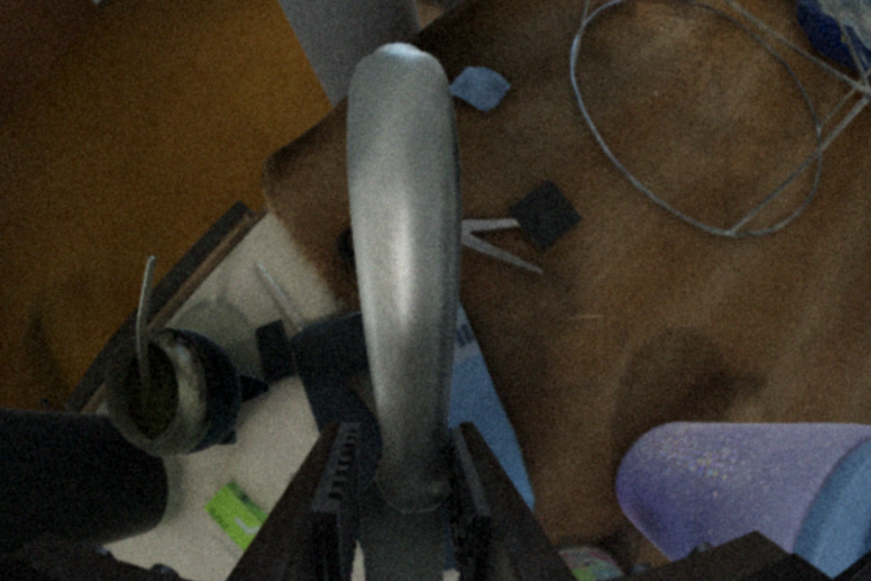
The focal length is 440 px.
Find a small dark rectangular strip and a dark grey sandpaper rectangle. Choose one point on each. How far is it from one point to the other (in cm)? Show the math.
Small dark rectangular strip: at (278, 358), depth ≈ 35.2 cm
Dark grey sandpaper rectangle: at (540, 205), depth ≈ 35.2 cm
Offset across the image ≈ 25.6 cm
Depth offset = 35.2 - 35.2 = 0.0 cm
Distance = sqrt(offset across the image^2 + depth offset^2) = sqrt(25.6^2 + 0.0^2) = 25.6 cm
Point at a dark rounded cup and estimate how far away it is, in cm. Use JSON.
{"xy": [186, 417], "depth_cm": 23.8}
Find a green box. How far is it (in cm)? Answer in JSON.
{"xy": [250, 519], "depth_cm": 29.4}
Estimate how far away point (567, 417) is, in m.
0.297
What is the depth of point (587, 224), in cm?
34.3
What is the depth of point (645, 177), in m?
0.347
